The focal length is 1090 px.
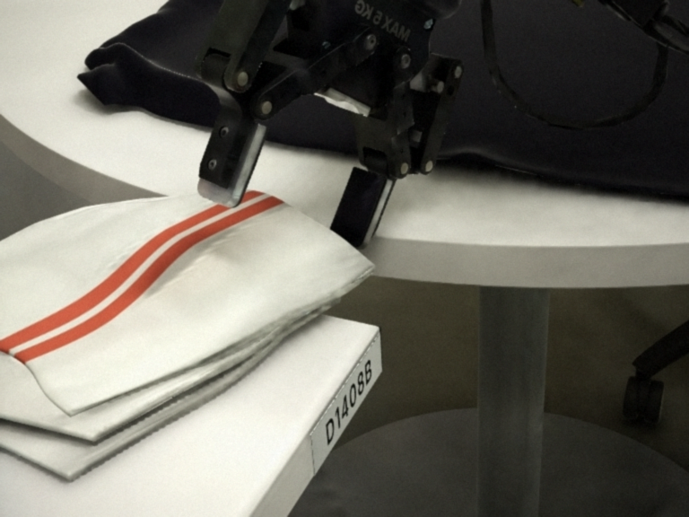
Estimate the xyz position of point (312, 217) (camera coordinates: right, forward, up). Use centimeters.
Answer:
(-1.7, 57.2, 2.1)

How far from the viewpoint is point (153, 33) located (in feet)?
2.631

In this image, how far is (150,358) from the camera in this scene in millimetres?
453

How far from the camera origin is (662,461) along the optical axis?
4.736ft

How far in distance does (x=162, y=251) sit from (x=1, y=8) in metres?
0.489

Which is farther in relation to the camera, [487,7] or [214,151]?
[487,7]

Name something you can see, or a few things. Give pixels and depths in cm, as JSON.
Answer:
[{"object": "office chair", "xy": [674, 346], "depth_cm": 150.5}, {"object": "white folded cloth", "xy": [196, 267], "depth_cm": 49.1}]

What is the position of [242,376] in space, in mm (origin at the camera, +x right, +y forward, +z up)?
(-43, 464, -50)

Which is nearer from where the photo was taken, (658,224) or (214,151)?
(214,151)

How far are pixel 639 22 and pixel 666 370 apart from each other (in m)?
1.230

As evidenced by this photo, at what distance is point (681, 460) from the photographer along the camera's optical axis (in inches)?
57.76

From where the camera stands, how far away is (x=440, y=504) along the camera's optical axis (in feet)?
4.484

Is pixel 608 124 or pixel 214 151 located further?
pixel 608 124

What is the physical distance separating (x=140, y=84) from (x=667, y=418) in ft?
3.514

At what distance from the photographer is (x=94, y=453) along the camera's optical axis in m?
0.420

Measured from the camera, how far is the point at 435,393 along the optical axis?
1.616 metres

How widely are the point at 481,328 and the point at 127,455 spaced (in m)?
0.715

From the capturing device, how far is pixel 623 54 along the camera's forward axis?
728 millimetres
